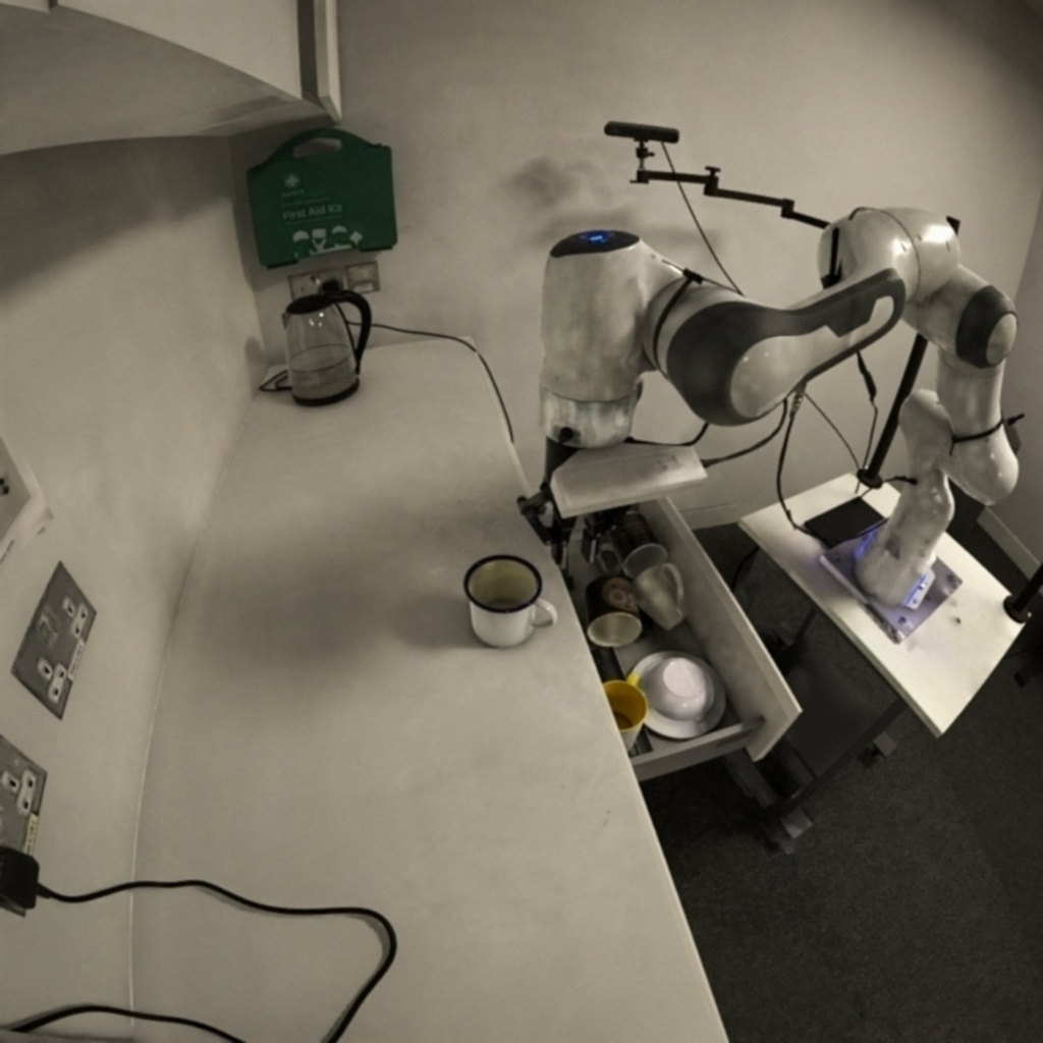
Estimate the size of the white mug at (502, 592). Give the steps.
Real size: about 11.3 cm
Endpoints: (487, 556), (523, 640)
Size in pixels = sqrt((523 - 487)^2 + (640 - 556)^2) = 91 px
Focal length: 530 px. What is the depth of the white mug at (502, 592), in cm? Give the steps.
Distance from the camera = focal length * real size / size in pixels = 530 * 11.3 / 91 = 65.8 cm
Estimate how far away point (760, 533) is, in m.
1.02
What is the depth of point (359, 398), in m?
1.15
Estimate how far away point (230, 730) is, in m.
0.54
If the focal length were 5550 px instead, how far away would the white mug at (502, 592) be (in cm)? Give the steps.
Distance from the camera = focal length * real size / size in pixels = 5550 * 11.3 / 91 = 689.2 cm
